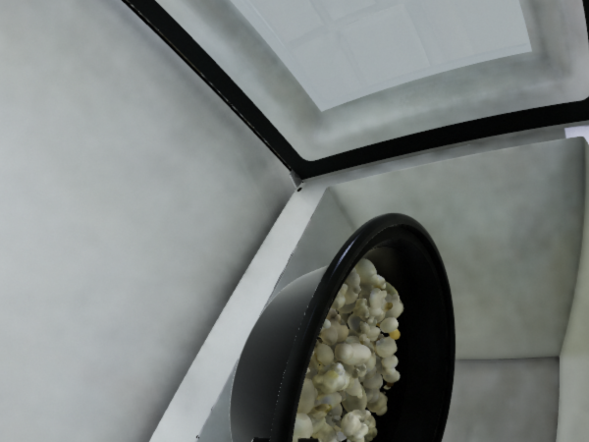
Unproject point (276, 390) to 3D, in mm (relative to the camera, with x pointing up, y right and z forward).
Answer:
(-54, -6, 93)

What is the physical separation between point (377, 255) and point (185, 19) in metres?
0.20

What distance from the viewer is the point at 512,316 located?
0.30 m

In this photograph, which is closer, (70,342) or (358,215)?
(70,342)

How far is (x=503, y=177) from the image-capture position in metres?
0.21

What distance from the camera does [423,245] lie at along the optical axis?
170 millimetres

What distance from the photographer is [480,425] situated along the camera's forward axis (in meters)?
0.32

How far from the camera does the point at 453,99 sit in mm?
192

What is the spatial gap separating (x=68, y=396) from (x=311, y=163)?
263mm

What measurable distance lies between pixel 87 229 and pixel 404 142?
0.23 meters

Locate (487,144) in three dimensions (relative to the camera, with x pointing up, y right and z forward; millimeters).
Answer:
(58, 143, 206)

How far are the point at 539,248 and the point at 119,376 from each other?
0.35 m

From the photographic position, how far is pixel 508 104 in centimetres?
17.5

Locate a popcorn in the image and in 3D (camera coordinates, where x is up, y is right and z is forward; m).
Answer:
[393,307], at (-0.046, 0.052, 0.161)

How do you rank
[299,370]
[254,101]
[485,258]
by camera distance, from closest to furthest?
1. [299,370]
2. [254,101]
3. [485,258]

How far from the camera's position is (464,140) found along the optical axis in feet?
0.71

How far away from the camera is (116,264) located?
18.4cm
